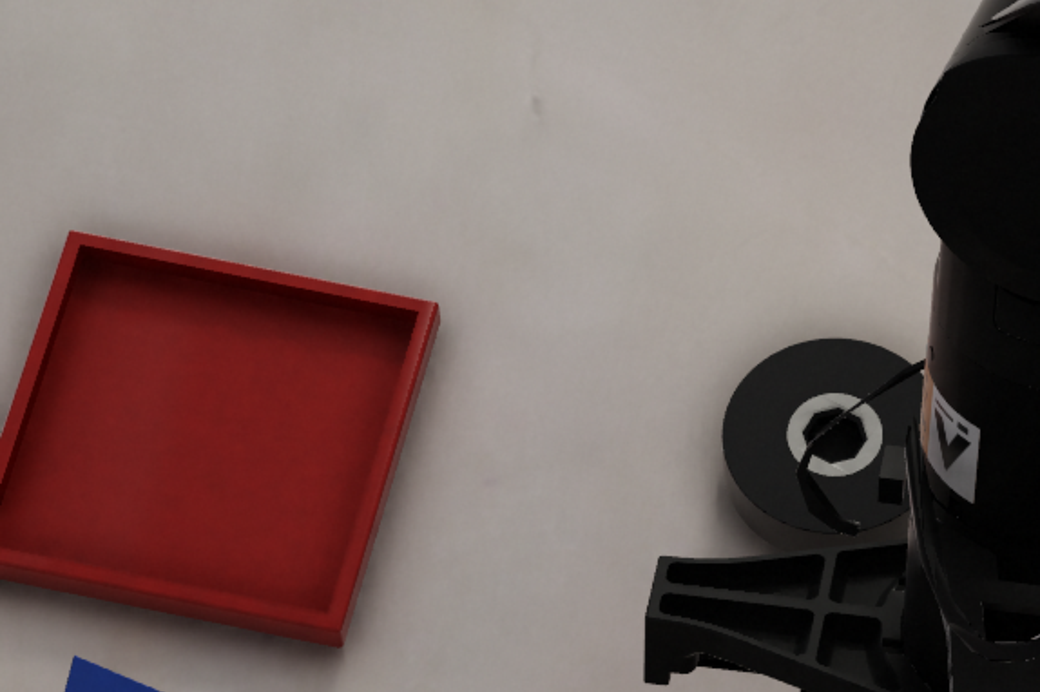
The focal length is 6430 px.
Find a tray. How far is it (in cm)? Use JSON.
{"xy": [221, 442], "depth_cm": 148.9}
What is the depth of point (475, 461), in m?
1.492
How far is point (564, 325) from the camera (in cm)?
150.9
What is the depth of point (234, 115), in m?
1.536
